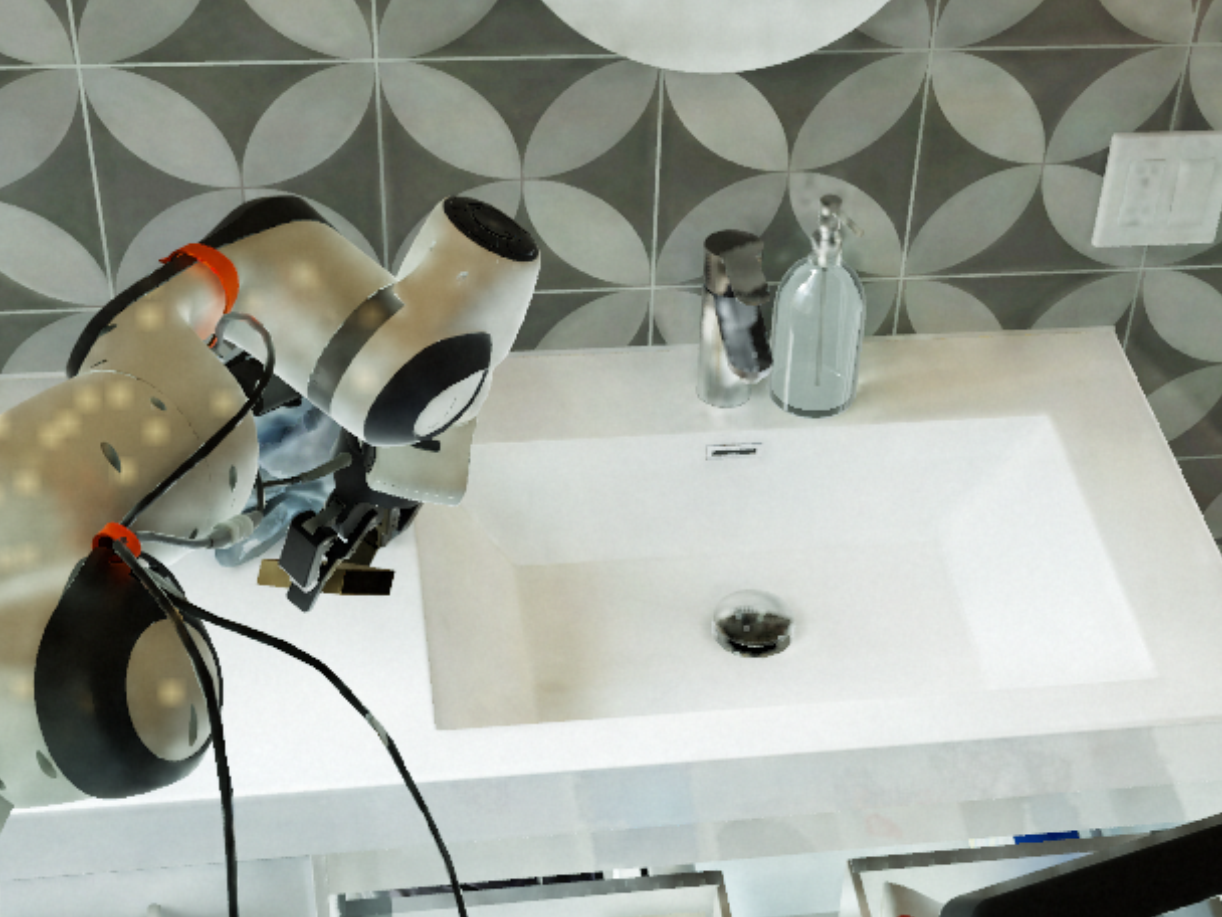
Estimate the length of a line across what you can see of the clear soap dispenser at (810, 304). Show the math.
True size: about 7.6 cm
Edge pixels: (776, 301), (865, 311)
Apparent size = sqrt((865 - 776)^2 + (311 - 301)^2) = 90 px
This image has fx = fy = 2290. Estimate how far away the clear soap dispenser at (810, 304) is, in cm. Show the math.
Depth = focal length * true size / apparent size = 2290 * 7.6 / 90 = 193.4 cm
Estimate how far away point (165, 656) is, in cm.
108.7
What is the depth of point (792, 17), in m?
1.81
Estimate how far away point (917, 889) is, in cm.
188.2
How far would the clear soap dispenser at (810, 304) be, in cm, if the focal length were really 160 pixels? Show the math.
Depth = focal length * true size / apparent size = 160 * 7.6 / 90 = 13.5 cm
